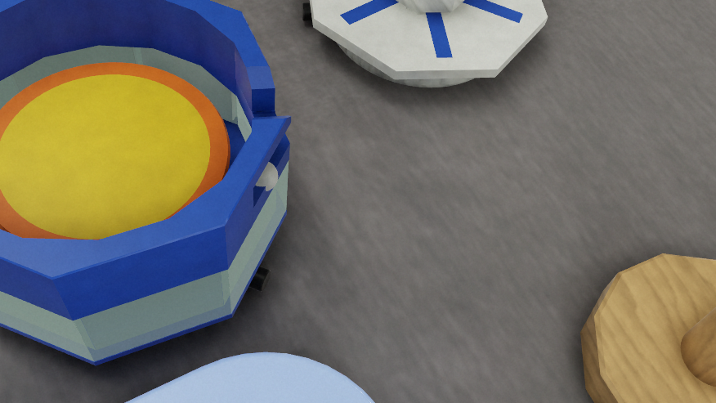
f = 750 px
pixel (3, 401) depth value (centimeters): 17
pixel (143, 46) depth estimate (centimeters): 19
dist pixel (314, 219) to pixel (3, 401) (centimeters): 9
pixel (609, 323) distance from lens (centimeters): 19
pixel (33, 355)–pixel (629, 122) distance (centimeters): 19
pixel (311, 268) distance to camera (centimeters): 20
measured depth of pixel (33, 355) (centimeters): 18
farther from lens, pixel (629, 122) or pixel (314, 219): pixel (629, 122)
